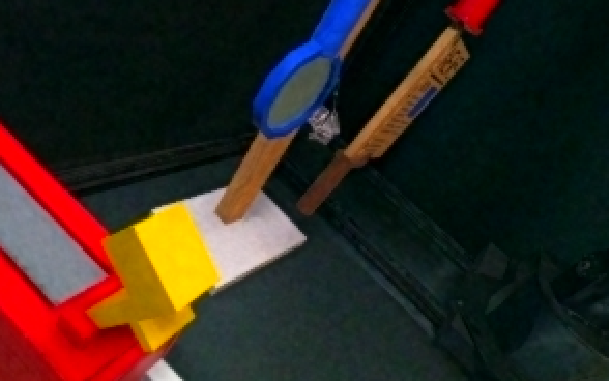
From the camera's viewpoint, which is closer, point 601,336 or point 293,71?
point 293,71

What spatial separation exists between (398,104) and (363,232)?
0.667 feet

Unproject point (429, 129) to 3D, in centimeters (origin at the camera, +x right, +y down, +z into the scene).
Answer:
(19.1, -9.2, 66.8)

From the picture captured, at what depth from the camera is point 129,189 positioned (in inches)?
16.25

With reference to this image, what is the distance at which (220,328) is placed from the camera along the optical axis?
1.151ft

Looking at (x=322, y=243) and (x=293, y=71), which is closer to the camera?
(x=293, y=71)

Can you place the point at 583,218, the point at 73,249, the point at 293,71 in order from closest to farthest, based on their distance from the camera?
the point at 73,249, the point at 293,71, the point at 583,218

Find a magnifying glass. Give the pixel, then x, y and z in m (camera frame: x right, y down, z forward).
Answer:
(295, 88), at (-0.006, -0.057, 0.242)

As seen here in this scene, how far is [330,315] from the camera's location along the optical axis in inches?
17.00

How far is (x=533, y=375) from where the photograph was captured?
0.452 m

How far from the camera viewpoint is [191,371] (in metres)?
0.309

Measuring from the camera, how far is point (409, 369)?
435 mm

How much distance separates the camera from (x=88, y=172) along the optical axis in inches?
14.96

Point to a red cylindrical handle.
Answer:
[473,3]

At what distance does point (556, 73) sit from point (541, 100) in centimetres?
3.6

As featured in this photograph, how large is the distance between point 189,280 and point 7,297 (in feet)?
0.179

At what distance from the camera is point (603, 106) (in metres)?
0.572

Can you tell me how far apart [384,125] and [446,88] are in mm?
263

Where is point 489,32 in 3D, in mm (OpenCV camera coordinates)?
(242, -206, 583)
